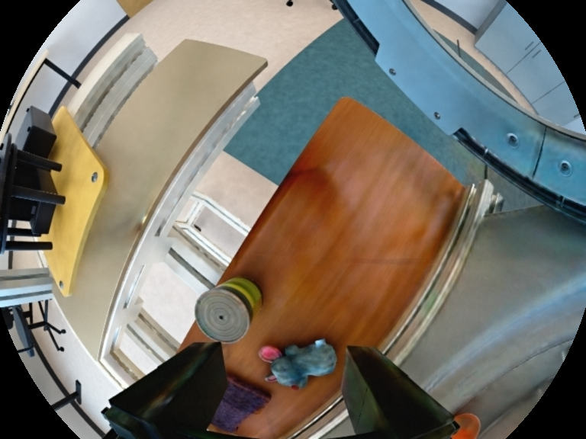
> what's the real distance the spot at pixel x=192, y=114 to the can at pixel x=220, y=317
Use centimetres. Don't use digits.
Fourteen centimetres
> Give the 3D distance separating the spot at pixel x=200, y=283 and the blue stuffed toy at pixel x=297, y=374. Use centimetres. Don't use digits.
Fourteen centimetres
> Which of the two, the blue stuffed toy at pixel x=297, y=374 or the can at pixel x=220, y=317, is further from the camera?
The blue stuffed toy
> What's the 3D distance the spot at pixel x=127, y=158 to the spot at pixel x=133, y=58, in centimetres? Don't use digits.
Twenty-one centimetres
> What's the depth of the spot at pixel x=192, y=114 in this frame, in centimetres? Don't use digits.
Twelve centimetres
